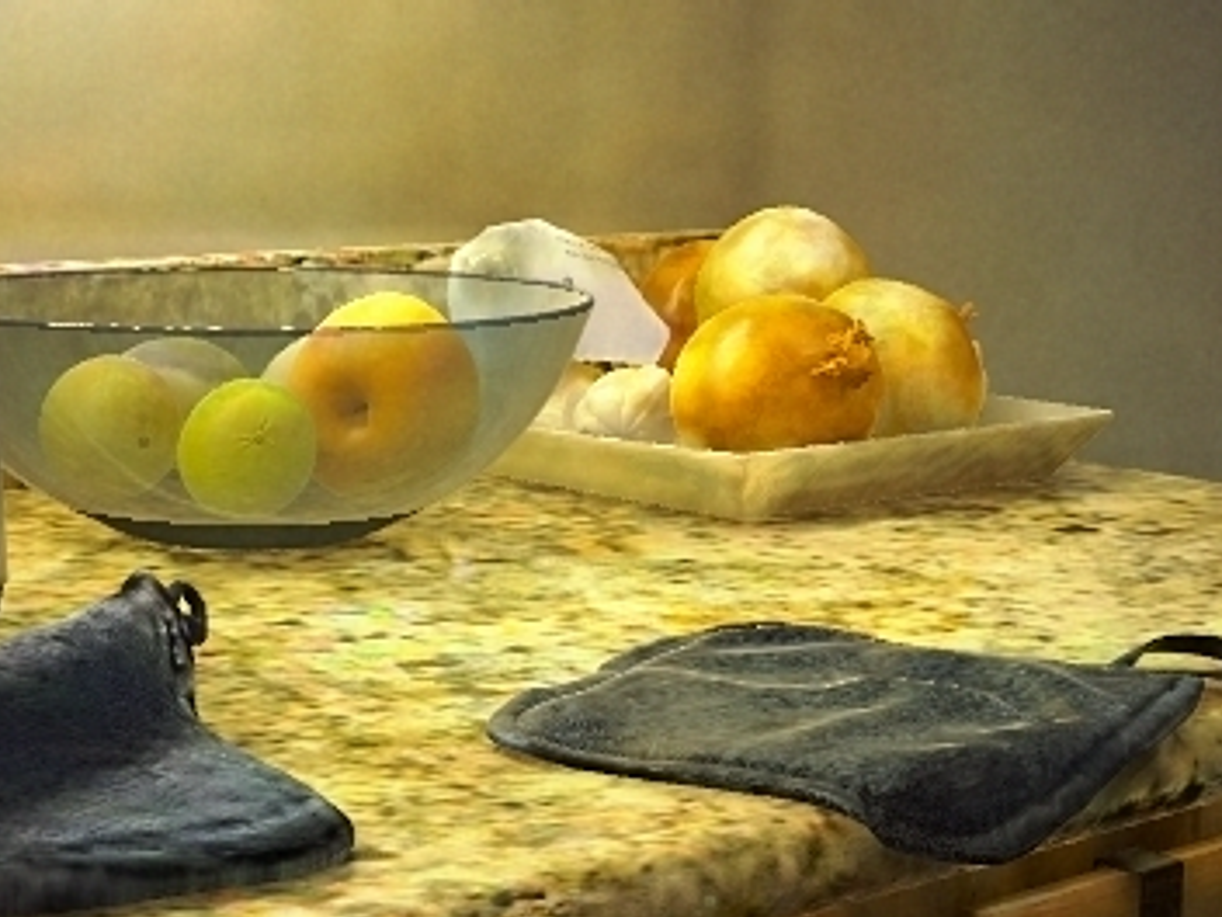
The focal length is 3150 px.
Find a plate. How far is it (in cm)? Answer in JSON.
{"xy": [897, 463], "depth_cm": 147.3}
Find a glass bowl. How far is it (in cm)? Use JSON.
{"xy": [151, 425], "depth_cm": 120.8}
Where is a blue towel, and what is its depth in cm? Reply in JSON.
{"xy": [109, 758], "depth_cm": 85.5}
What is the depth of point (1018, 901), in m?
1.030
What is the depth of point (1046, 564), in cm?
133.9
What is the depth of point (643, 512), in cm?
143.6
